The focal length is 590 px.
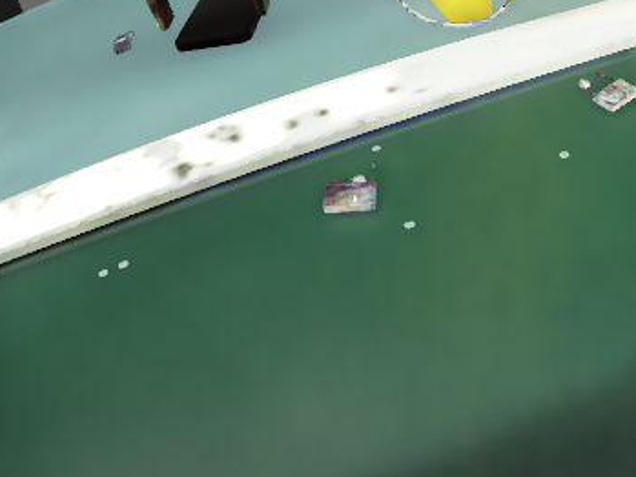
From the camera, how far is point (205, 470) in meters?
0.244

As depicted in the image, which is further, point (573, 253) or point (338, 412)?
point (573, 253)

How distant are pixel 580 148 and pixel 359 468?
22.7 centimetres

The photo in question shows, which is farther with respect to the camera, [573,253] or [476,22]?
[476,22]

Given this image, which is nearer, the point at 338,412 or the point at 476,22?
the point at 338,412

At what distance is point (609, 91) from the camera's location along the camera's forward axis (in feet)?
1.149

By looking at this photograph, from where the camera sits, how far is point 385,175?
0.345 metres

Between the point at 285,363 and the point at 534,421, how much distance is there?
11.8cm

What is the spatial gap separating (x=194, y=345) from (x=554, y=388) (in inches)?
6.88

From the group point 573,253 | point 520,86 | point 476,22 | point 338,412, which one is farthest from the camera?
point 476,22

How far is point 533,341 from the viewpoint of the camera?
255 mm

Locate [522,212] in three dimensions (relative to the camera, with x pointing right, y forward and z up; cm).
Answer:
(11.1, 30.7, 1.4)

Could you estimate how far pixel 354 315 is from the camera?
11.22 inches

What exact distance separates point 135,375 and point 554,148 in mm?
271

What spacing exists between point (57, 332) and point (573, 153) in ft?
1.051

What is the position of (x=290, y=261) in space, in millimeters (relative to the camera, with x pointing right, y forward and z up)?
(-15, 316, -12)

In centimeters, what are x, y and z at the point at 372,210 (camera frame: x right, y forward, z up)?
(3.1, 32.9, 1.6)

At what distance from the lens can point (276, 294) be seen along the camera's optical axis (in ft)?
0.994

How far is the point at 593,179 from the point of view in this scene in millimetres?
311

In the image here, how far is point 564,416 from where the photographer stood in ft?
0.749

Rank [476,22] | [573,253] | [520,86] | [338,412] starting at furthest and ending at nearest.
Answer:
[476,22], [520,86], [573,253], [338,412]

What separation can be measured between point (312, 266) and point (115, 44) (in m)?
0.366

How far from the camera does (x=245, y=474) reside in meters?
0.240
